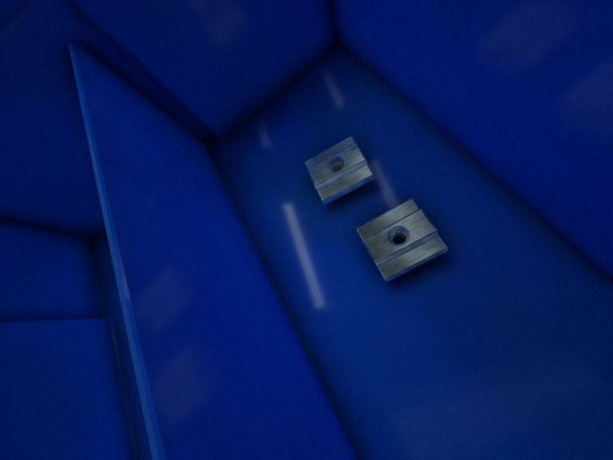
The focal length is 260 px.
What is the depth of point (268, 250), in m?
0.100
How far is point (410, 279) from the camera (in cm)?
8.0
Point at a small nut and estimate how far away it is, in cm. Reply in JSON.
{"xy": [381, 230], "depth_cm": 7.7}
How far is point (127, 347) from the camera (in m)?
0.111
